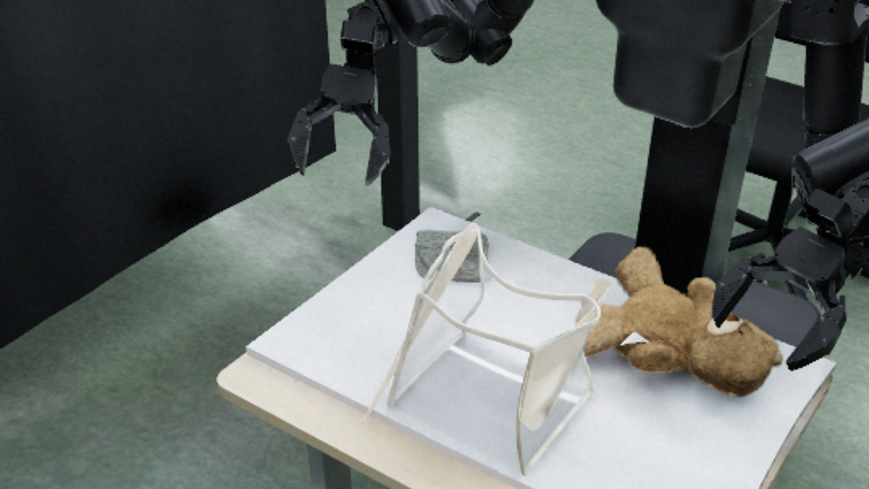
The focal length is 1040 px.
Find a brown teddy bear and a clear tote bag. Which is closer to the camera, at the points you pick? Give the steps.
Brown teddy bear: pixel (648, 339), depth: about 158.8 cm
Clear tote bag: pixel (485, 397), depth: about 142.0 cm
Compare the depths: 142.0 < 158.8
Closer to the camera: clear tote bag
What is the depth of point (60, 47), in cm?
208.4
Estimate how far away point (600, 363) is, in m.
1.662
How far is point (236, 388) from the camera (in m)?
1.604
